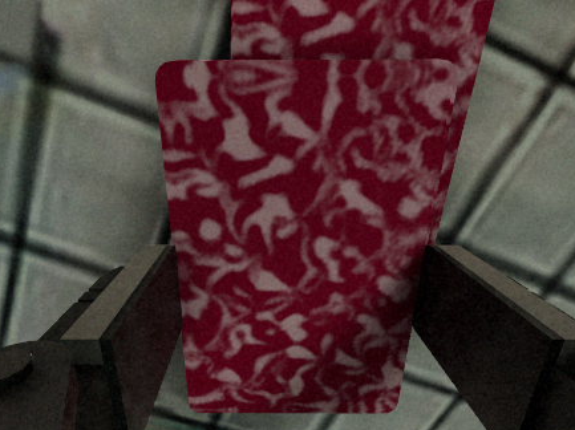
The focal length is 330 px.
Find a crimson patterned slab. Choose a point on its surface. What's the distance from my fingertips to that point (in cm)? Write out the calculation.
Where the fingertips would meet: pixel (299, 287), depth ≈ 7.9 cm
Crimson patterned slab: pixel (336, 189), depth ≈ 7.1 cm
Ahead = object depth - fingertip depth = 7.1 - 7.9 = -0.8 cm
Right of the fingertips ≈ 0.7 cm
Down from the fingertips ≈ -2.2 cm
Straight-line distance = √(ahead² + right² + down²) = √((-0.8)² + 0.7² + (-2.2)²) = 2.4 cm
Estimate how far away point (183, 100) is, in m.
0.07
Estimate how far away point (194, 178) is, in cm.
7.0
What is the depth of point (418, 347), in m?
0.11
